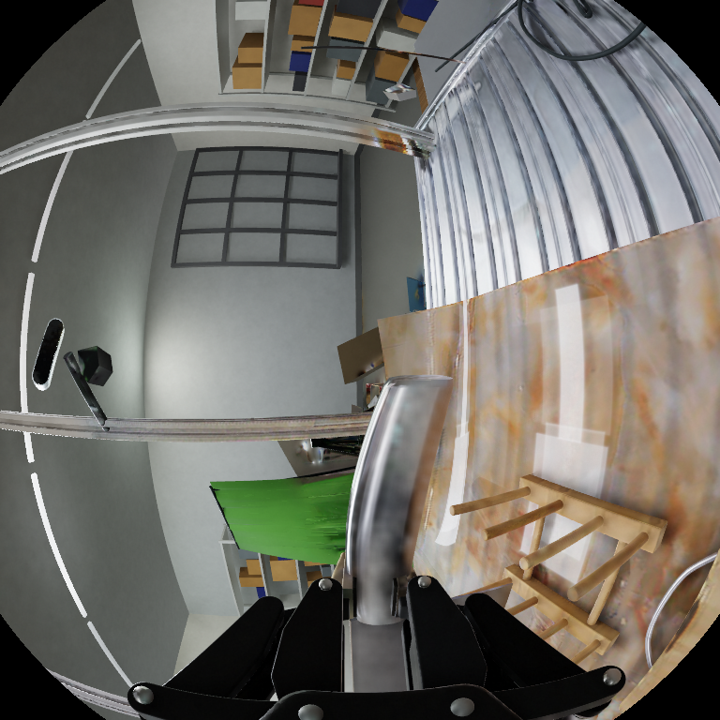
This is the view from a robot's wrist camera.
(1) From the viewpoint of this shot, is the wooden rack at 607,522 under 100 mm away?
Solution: No
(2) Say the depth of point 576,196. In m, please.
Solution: I'd say 0.195 m.
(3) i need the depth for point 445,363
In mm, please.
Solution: I'd say 411 mm.
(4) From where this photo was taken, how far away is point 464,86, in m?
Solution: Somewhere near 0.312 m.
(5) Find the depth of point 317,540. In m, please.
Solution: 1.754 m.
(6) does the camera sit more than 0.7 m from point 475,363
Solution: No
